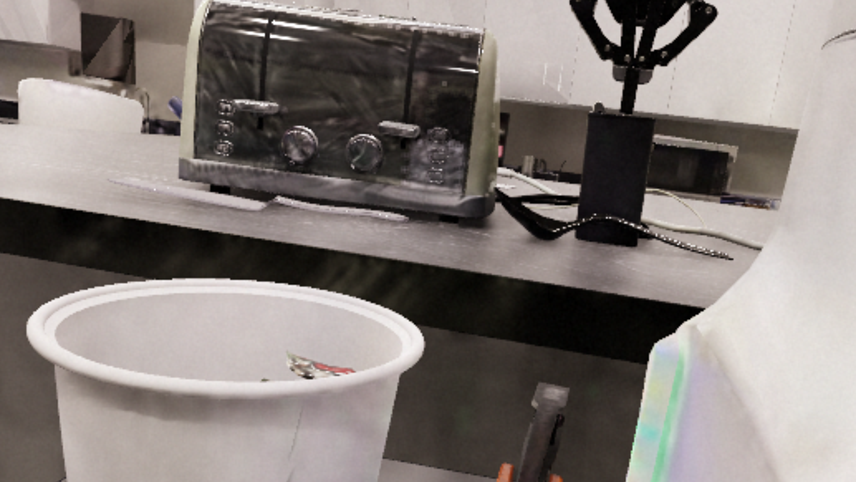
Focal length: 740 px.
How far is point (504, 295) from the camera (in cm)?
43.2
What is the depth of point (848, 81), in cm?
12.0
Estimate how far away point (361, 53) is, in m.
0.63
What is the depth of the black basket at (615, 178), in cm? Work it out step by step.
Physical size ≈ 8.6 cm
Edges: (613, 215), (623, 114)
Size in the image = √((623 − 613)² + (215 − 114)²) = 101 px
Distance = focal length × physical size ÷ size in the image = 740 × 8.6 ÷ 101 = 63.0 cm
